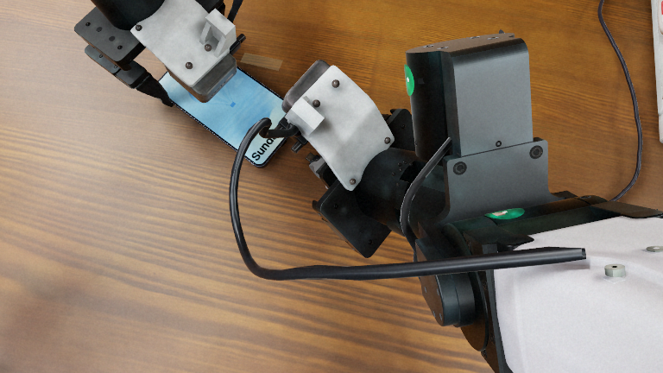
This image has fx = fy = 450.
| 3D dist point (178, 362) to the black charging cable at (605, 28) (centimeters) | 50.3 |
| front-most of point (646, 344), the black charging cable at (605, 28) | point (646, 344) |
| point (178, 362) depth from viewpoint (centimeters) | 39.0 |
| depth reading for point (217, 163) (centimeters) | 44.2 |
